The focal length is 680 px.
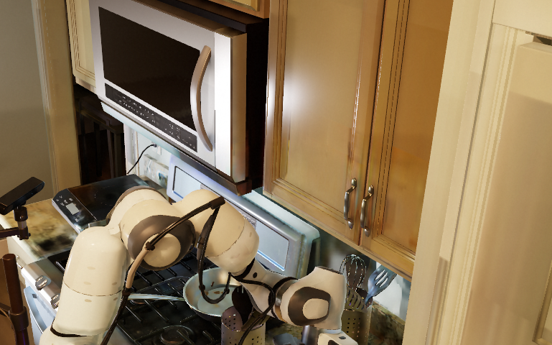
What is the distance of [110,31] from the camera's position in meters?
2.079

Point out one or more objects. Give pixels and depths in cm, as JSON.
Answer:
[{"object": "microwave", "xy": [135, 38], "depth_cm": 196.2}]

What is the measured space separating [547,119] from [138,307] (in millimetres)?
1627

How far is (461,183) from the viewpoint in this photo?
2.868 ft

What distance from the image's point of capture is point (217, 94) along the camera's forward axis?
5.558 feet

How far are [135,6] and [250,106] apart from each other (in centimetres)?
49.3

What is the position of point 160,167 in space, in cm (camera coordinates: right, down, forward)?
(-48.6, -2.2, 288.6)

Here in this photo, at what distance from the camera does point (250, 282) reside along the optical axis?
4.913 ft

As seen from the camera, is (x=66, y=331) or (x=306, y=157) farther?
(x=306, y=157)

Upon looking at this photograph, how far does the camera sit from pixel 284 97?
1631 millimetres

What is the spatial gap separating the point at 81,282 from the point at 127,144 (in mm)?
1927

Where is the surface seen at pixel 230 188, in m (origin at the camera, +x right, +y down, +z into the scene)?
(-0.120, 0.043, 1.794)

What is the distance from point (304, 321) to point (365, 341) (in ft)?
1.999

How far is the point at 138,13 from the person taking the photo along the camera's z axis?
6.268ft

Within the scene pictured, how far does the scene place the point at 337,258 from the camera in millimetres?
2134

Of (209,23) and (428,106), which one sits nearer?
(428,106)

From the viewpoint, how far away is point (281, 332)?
6.696 ft

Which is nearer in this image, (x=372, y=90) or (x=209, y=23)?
(x=372, y=90)
